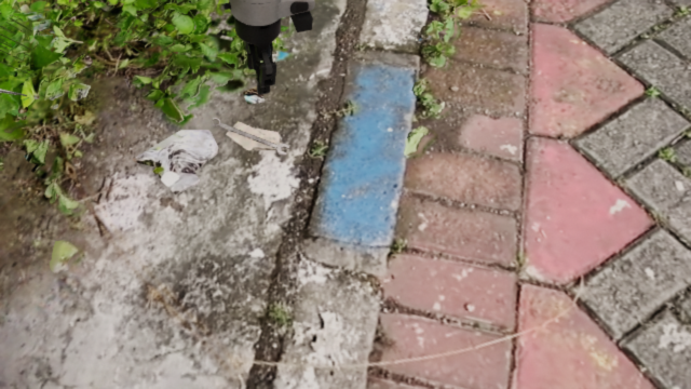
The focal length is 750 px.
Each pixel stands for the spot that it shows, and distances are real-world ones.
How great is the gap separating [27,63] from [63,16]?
0.099 metres

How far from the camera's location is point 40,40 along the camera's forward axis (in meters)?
1.260

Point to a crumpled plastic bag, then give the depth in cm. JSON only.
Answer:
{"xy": [185, 148], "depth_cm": 126.5}

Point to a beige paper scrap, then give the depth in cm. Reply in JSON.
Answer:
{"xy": [272, 136], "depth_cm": 132.5}

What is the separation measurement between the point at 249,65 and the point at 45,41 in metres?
0.342

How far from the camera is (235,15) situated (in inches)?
45.97

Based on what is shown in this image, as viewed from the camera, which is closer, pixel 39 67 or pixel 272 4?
pixel 272 4

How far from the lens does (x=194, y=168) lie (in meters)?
1.265

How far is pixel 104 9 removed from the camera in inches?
50.45

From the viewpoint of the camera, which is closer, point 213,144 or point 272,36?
point 272,36

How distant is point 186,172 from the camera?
4.111 feet

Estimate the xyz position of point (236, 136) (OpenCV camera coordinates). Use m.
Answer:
(-0.190, -0.101, 1.317)

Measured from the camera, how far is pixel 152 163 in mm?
1263

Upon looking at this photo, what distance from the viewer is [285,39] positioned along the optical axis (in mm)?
1418

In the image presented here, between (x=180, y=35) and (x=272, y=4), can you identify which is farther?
(x=180, y=35)

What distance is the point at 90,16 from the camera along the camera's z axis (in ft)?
4.184

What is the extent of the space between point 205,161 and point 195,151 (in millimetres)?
23

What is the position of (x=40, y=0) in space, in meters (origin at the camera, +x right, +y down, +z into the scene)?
(-0.542, -0.344, 1.337)

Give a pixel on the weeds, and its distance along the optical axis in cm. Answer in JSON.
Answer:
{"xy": [57, 23], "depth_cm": 131.6}

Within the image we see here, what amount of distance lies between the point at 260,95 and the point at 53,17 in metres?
0.372
